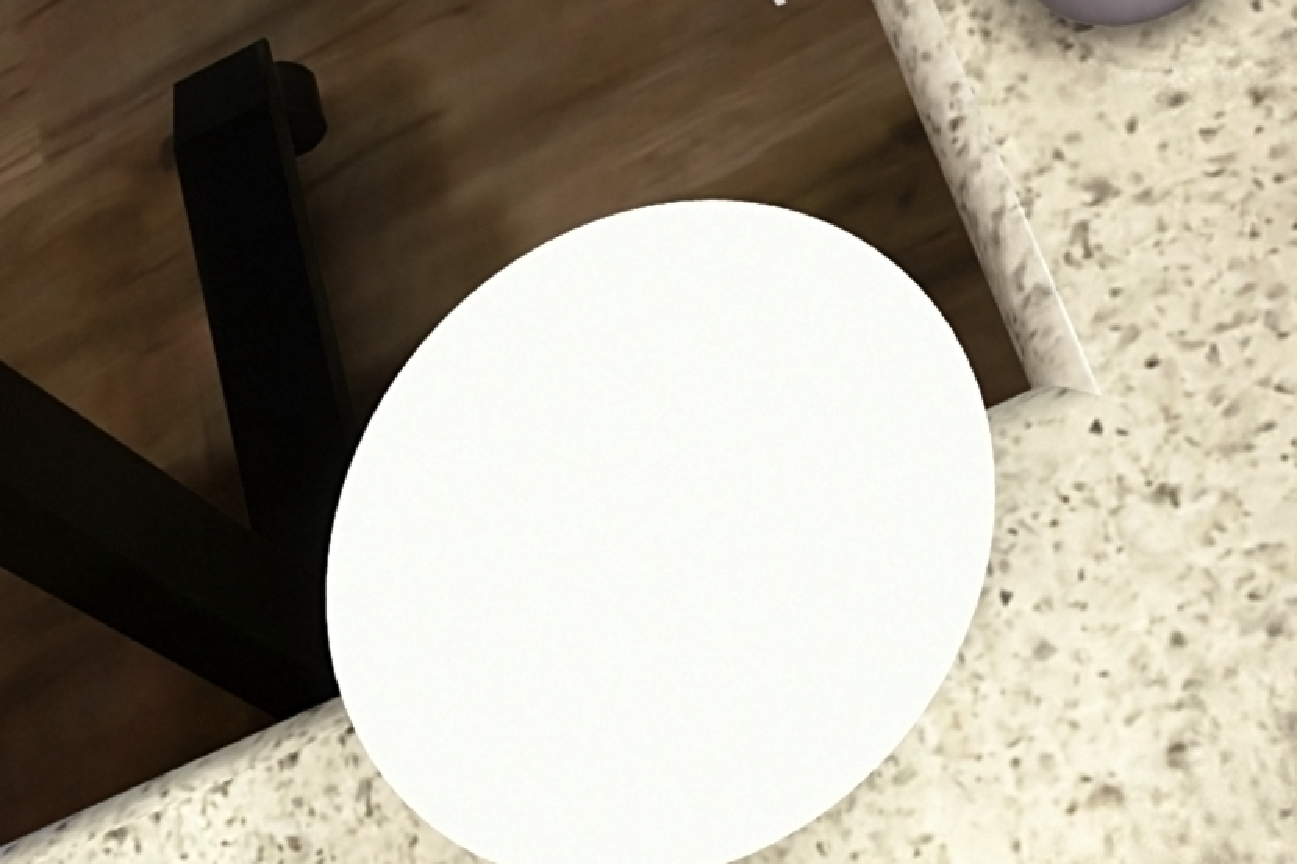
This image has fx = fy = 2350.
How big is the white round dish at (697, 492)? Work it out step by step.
True span ≈ 12.9 cm
Edge pixels: (404, 799), (917, 286)
Span in pixels = √((917 - 404)² + (799 - 286)²) = 725 px
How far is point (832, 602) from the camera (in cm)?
46.0
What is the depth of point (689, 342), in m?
0.46
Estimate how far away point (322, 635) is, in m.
1.40
